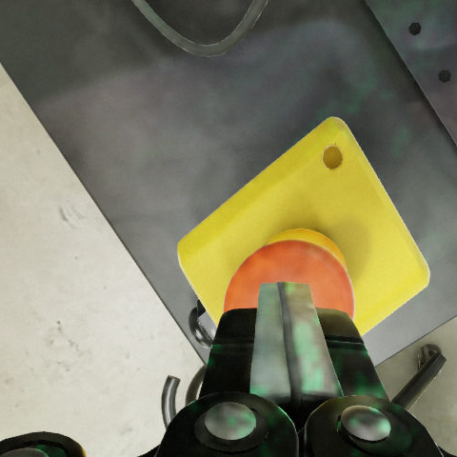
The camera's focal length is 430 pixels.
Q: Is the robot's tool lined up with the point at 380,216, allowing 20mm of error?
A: no
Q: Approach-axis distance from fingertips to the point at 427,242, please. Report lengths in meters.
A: 0.124m
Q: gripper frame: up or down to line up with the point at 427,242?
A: down
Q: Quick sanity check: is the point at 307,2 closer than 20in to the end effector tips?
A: yes
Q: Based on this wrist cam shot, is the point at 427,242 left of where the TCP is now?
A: no
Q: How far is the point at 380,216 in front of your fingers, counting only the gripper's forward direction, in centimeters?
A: 6.7cm
